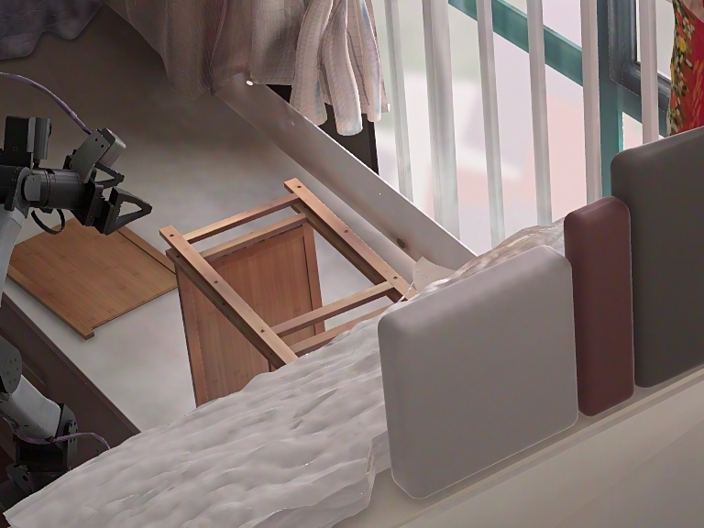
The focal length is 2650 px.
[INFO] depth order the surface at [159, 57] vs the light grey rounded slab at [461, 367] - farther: surface at [159, 57]
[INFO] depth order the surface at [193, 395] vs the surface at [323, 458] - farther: surface at [193, 395]
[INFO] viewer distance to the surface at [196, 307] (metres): 3.91
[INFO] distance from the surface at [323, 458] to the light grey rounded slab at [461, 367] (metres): 0.20
